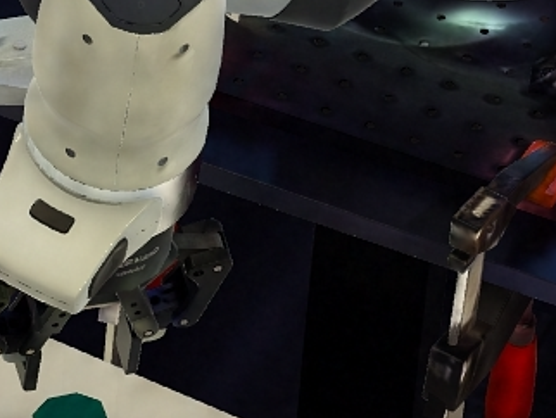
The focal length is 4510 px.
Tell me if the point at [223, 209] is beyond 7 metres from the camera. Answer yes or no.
no
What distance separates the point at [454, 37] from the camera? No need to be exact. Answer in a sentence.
The photo places the point at [454, 37] at a depth of 2.5 metres.
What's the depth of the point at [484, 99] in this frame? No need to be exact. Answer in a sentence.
From the lens, the point at [484, 99] is about 2.4 metres away.
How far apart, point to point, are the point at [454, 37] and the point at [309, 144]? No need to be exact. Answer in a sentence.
Going straight from the point at [454, 37] to the point at [309, 144] covers 0.1 metres.
